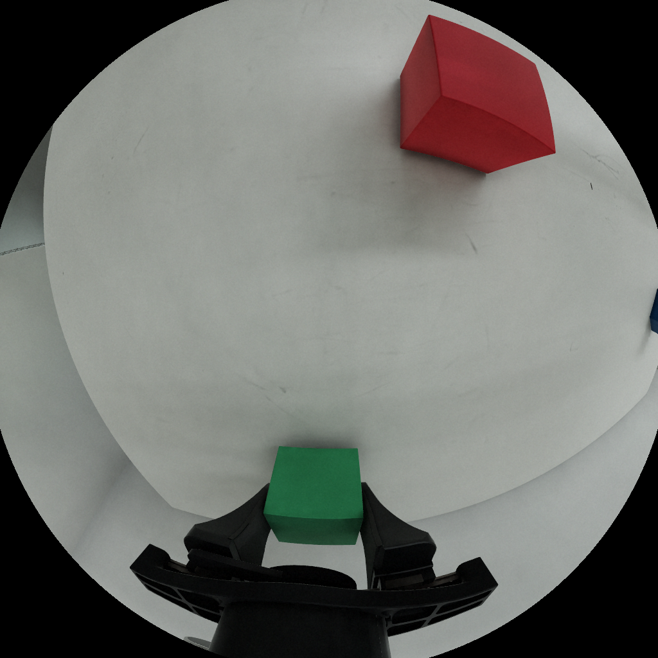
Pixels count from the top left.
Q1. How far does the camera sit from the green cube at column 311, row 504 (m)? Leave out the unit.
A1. 0.097

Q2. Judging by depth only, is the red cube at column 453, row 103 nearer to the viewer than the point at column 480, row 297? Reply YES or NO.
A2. YES

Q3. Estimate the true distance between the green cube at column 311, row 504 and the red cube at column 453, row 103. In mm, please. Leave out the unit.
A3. 172

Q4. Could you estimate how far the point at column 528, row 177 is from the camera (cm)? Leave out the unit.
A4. 8.3

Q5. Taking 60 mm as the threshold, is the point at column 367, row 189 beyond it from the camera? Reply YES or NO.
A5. YES

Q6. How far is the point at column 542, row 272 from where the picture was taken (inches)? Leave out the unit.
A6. 4.0

